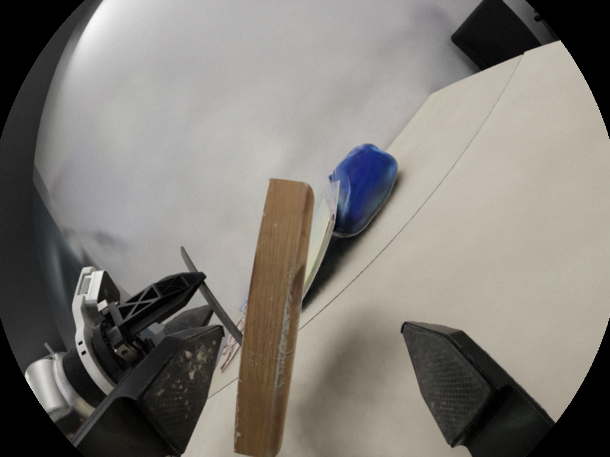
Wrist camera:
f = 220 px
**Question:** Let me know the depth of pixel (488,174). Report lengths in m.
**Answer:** 0.167 m

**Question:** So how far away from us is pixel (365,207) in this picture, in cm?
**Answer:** 34.2 cm

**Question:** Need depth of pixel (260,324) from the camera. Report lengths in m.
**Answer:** 0.101 m

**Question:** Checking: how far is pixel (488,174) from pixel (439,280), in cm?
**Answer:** 12.5 cm

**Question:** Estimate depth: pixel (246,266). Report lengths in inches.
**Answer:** 30.8 in

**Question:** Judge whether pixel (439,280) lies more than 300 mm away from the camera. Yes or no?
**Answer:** no

